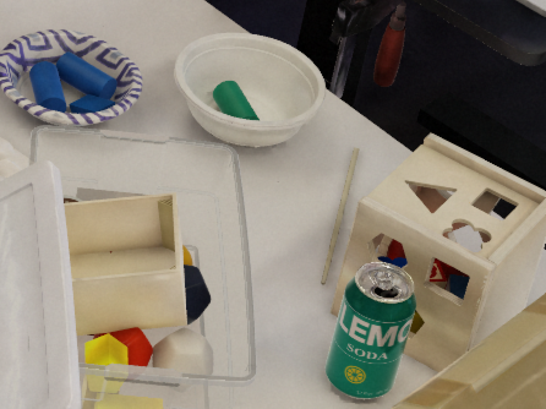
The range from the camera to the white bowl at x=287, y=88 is 2.77 m.
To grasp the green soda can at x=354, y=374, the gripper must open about 0.07 m.
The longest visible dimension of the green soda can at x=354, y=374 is 0.13 m.
